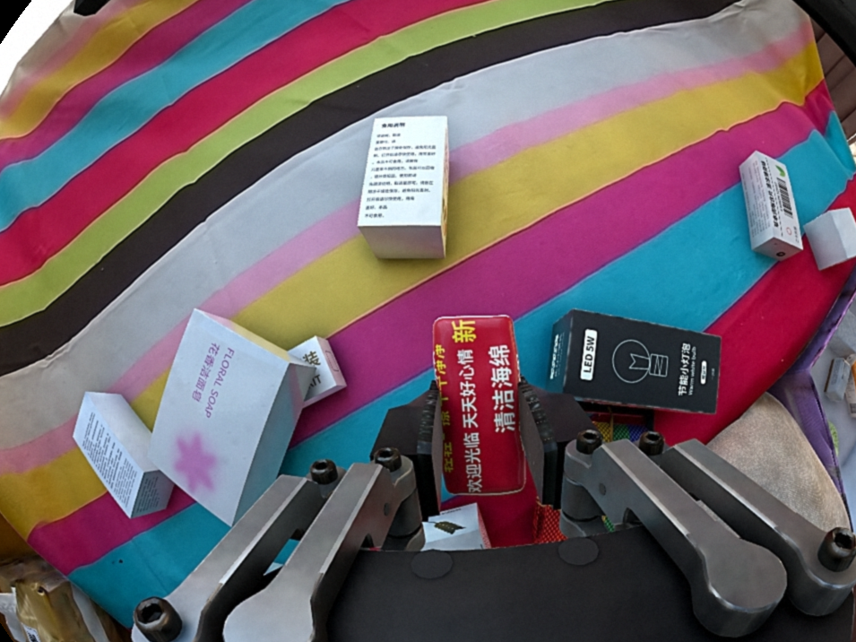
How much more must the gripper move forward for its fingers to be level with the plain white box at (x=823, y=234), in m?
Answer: 0.062 meters.
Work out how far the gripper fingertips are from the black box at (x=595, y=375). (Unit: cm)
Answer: 5.4 centimeters.
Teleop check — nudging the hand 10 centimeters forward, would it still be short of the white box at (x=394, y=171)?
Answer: No.
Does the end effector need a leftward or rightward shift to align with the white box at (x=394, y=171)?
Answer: Left.
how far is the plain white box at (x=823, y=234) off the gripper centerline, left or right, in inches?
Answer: Right 11.0 inches.
